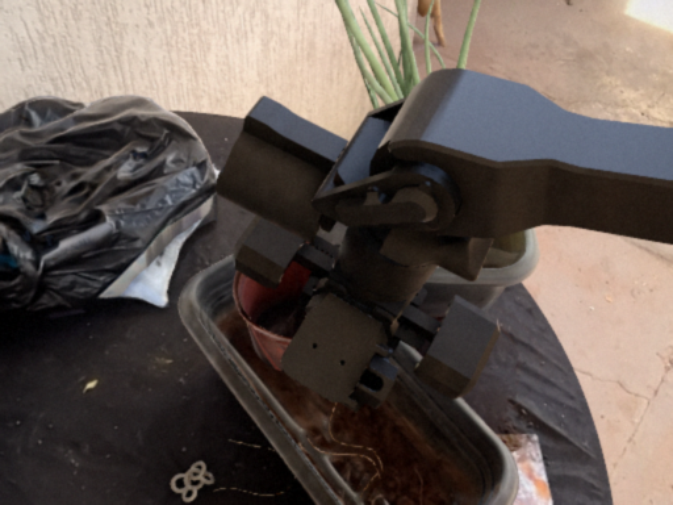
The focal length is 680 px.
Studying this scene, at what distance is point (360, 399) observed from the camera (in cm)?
41.7

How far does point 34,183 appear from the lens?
2.447ft

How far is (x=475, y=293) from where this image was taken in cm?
65.0

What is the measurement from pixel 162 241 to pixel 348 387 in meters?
0.38

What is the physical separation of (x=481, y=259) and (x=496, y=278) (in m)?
0.26

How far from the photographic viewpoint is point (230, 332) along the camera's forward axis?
0.69m

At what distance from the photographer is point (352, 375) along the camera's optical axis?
0.42m

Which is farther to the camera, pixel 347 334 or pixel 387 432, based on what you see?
pixel 387 432

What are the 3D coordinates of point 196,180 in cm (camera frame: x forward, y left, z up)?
(72.7, 14.9, 7.6)

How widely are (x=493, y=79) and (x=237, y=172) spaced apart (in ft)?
0.46

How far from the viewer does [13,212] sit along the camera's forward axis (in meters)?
0.68

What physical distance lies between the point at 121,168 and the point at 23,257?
0.438 ft

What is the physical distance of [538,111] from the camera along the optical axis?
0.31 meters

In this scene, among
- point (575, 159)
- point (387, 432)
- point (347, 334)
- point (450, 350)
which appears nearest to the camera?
point (575, 159)

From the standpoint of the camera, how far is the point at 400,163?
0.31 metres

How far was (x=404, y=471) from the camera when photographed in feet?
2.00

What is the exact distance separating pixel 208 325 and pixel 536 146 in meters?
0.42

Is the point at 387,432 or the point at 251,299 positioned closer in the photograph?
the point at 251,299

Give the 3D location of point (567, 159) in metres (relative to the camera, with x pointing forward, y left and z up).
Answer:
(0.286, -0.097, 0.039)

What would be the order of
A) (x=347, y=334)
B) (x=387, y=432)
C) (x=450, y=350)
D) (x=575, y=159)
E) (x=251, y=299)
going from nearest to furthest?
(x=575, y=159) → (x=347, y=334) → (x=450, y=350) → (x=251, y=299) → (x=387, y=432)

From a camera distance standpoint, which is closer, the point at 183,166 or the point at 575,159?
the point at 575,159

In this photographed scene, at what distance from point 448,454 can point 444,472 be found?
2.7 centimetres

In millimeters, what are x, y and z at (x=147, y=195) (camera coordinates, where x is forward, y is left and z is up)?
(692, 192, 58)
